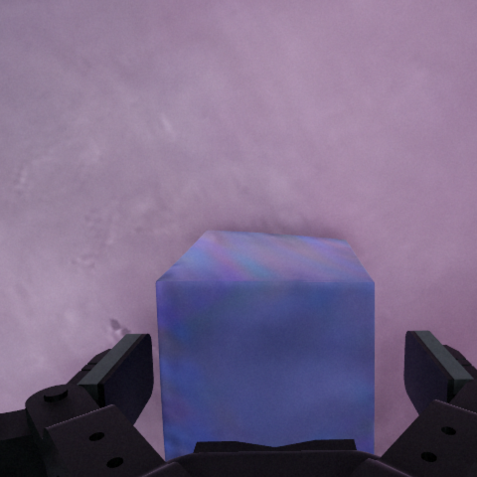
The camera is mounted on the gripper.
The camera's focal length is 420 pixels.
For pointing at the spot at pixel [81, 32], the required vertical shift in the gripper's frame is up.
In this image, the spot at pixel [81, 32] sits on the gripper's left.
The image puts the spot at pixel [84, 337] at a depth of 209 mm.
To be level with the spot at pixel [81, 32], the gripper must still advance 59 mm.
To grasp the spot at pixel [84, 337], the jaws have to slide left.
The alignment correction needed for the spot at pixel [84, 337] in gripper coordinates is 96 mm left and 17 mm down.
